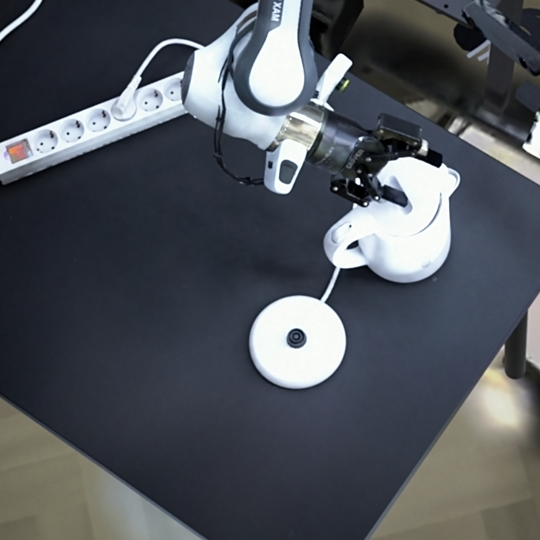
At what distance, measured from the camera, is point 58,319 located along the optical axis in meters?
2.30

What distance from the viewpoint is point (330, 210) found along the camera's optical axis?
2324 millimetres

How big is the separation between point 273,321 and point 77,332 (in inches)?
11.22

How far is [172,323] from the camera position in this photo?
2.28 m

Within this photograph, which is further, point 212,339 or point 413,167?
point 212,339

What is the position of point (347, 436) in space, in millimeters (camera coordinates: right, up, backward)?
(108, -232, -2202)

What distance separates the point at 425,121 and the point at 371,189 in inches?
12.16

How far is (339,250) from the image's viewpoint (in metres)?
2.16

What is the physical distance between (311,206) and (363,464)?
0.40 metres

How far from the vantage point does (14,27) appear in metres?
2.47

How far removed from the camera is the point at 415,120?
236.5 cm

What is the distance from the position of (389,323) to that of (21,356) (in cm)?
53.0

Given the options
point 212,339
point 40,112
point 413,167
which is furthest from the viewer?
point 40,112

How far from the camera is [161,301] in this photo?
229.4cm

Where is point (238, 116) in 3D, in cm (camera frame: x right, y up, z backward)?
(-4.0, 19.2, -198.0)

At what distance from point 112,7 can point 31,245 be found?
41.0cm

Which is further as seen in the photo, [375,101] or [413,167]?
[375,101]

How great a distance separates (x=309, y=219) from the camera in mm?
2322

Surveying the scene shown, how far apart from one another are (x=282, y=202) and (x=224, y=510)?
18.29 inches

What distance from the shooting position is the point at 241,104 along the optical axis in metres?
1.98

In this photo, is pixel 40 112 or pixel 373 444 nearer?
pixel 373 444

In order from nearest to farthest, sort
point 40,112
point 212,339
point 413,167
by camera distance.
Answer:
point 413,167 < point 212,339 < point 40,112

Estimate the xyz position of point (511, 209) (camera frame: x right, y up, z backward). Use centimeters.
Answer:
(35.1, 8.9, -230.4)
